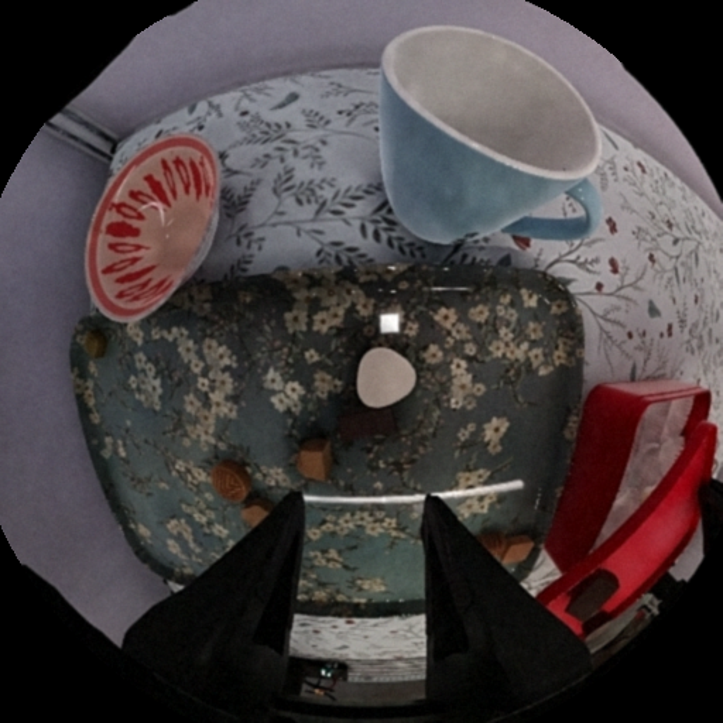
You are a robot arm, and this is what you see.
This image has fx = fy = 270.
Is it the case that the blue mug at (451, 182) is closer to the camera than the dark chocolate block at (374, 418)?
Yes
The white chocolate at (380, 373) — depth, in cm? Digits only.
15.0
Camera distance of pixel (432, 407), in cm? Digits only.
16.8
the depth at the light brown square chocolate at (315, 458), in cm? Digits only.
15.4
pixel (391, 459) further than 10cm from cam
Yes
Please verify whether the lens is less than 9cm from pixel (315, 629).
No
